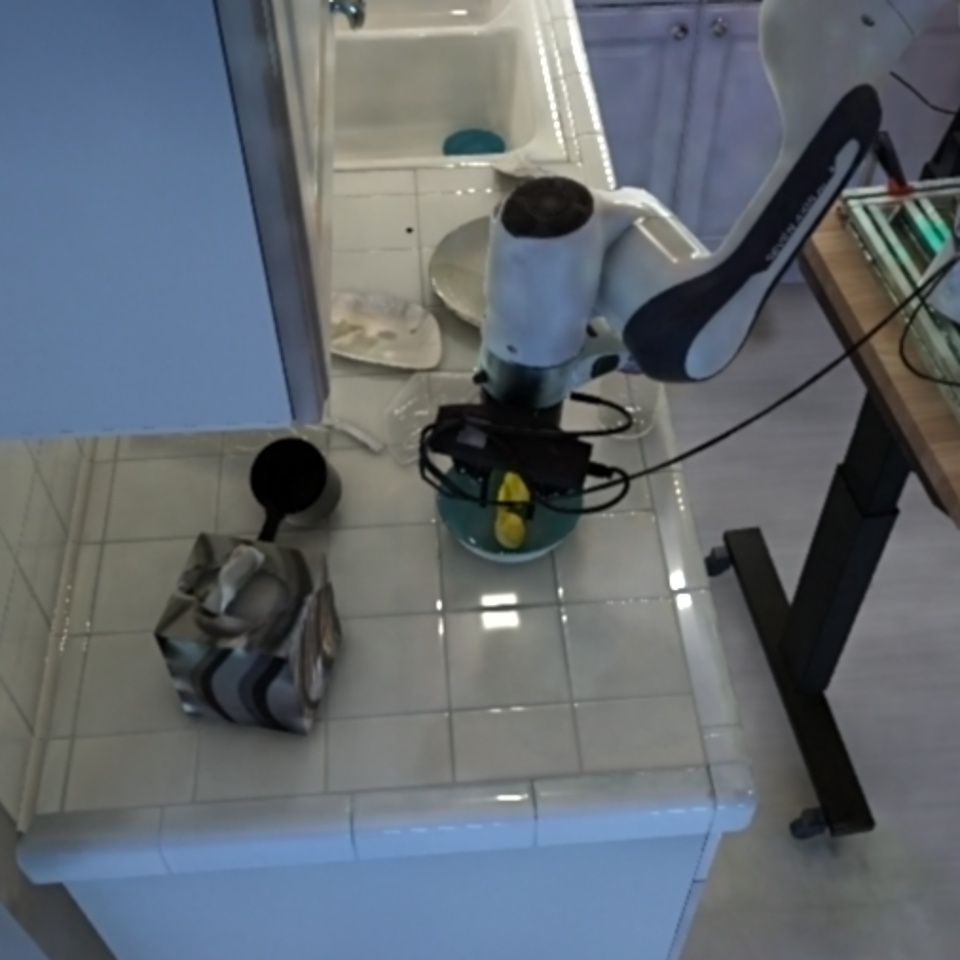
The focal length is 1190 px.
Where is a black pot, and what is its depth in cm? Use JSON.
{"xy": [291, 469], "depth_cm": 121.9}
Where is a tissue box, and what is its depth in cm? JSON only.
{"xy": [211, 663], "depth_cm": 99.1}
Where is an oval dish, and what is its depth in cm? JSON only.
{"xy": [382, 342], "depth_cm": 137.5}
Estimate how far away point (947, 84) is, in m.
2.47
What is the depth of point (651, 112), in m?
2.46
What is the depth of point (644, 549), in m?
1.20
